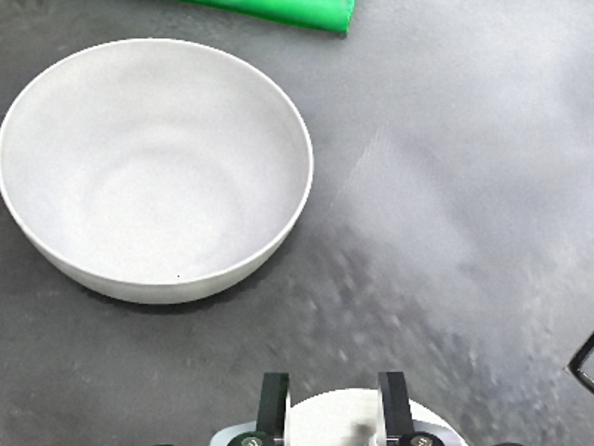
Is the spot at pixel x=196, y=405 or the spot at pixel x=304, y=2 the nearer one? Reply in plain English.
From the camera's viewpoint, the closer of the spot at pixel x=196, y=405 and the spot at pixel x=304, y=2 is the spot at pixel x=196, y=405.
What is the depth value of the white bowl @ x=128, y=209? Reply in plain English.
The scene depth at the white bowl @ x=128, y=209 is 46 centimeters.
Please tell me the depth of the spot at pixel x=531, y=356 as seen from the camera. Reply in plain English.
Measured from the camera, the spot at pixel x=531, y=356 is 45 centimeters away.
Where along the depth axis is the spot at pixel x=565, y=325, counting from the camera? Reply in plain English.
The depth of the spot at pixel x=565, y=325 is 47 centimeters.
